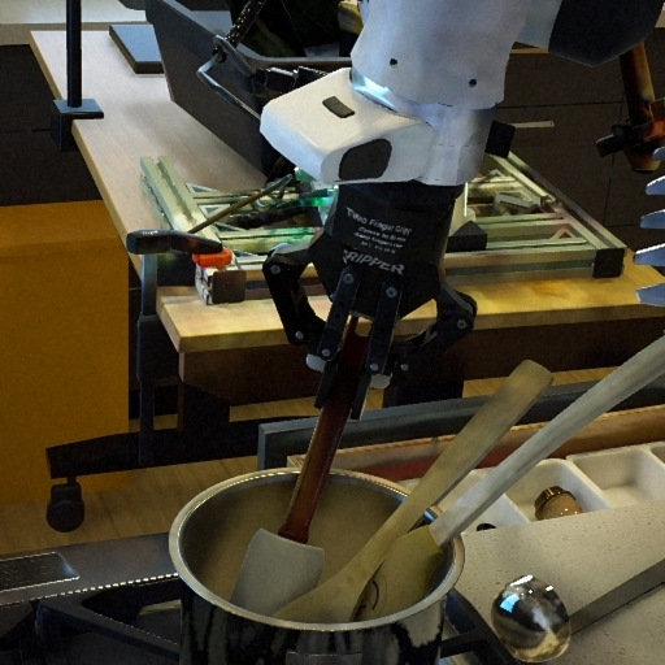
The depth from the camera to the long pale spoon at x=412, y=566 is 81.1 cm.
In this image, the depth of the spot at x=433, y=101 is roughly 73.2 cm.
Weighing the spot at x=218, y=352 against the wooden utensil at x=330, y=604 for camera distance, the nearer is the wooden utensil at x=330, y=604.
